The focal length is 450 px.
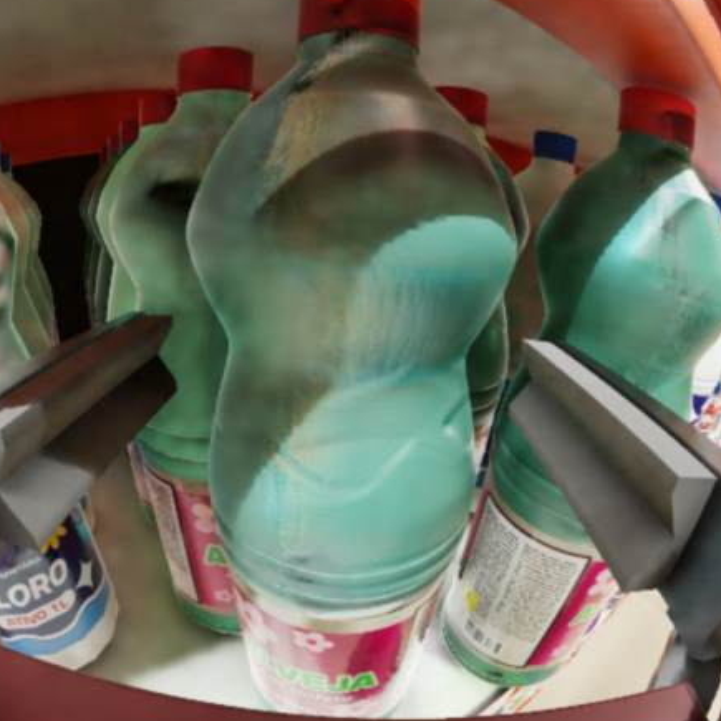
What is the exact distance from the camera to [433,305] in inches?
3.01

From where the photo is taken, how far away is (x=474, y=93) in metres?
0.167

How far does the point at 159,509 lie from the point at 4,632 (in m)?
0.098

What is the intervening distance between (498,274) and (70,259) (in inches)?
21.08

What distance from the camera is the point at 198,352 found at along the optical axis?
0.453ft

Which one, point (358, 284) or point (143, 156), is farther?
point (143, 156)

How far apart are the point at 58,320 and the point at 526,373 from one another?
21.00 inches

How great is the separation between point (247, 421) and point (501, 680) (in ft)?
0.593

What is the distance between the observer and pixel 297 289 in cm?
7.3

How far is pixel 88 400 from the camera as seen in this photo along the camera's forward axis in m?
0.068

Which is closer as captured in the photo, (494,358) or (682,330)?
(682,330)

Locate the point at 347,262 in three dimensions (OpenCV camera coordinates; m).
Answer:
(-0.002, -0.015, 0.069)

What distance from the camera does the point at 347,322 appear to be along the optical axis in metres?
0.076

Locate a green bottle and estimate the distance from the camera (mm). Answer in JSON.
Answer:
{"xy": [363, 454], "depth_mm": 89}

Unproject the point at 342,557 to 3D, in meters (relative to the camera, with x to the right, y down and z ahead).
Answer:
(-0.004, 0.043, 0.092)

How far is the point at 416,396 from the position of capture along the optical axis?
91 mm

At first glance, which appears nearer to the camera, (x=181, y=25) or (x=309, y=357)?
(x=309, y=357)

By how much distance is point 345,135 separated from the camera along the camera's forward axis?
6.8 centimetres
